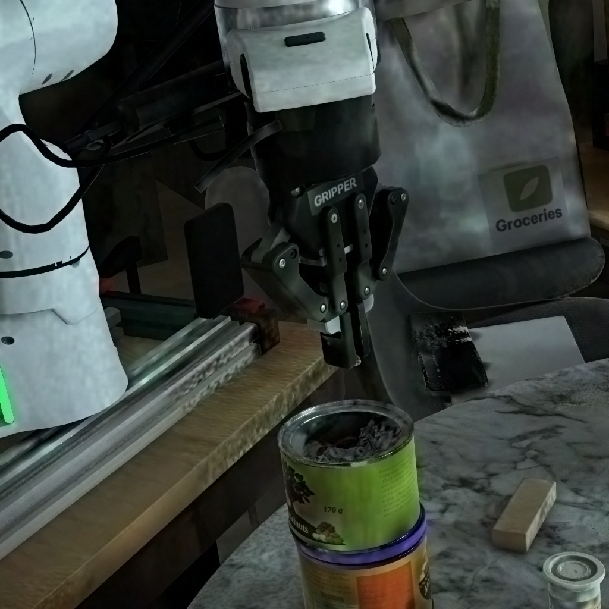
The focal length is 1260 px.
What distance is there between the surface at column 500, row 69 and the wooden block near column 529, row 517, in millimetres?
approx. 1337 millimetres
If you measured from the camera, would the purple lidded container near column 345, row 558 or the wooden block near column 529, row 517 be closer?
the purple lidded container
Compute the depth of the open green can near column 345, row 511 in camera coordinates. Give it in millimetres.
approx. 763 millimetres
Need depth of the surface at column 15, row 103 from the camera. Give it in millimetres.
approx. 1020 millimetres
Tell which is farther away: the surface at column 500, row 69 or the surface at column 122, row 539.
the surface at column 500, row 69
